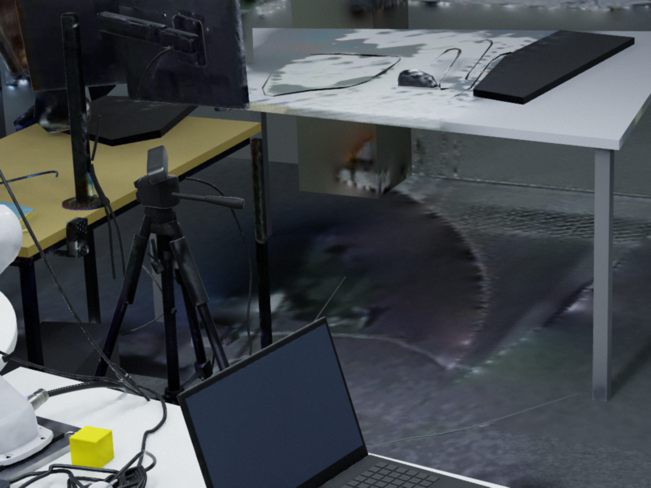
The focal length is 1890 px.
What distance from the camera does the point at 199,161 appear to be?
477.3cm

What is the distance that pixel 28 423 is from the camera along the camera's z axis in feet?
10.003

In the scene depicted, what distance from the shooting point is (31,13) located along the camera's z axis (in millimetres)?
4567

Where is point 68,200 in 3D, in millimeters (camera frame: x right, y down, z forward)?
(-601, -102, 4406)

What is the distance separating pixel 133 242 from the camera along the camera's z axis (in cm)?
358.4

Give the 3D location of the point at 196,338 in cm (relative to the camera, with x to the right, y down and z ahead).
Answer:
(-26.0, 19.2, 380.6)

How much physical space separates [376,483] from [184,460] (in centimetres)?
34.1

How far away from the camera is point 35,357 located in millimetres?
4201

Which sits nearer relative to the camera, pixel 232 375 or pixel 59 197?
pixel 232 375

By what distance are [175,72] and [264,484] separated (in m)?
1.765

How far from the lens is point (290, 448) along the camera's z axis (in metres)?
2.859

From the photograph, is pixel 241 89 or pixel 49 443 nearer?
pixel 49 443

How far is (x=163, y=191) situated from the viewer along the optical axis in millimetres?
3538

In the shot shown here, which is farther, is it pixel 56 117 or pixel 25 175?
pixel 56 117

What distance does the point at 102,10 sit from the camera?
458.5 centimetres

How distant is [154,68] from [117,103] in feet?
2.720

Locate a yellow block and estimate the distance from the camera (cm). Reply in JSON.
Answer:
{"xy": [96, 452], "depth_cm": 300.3}

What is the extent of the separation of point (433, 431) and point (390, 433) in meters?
0.112
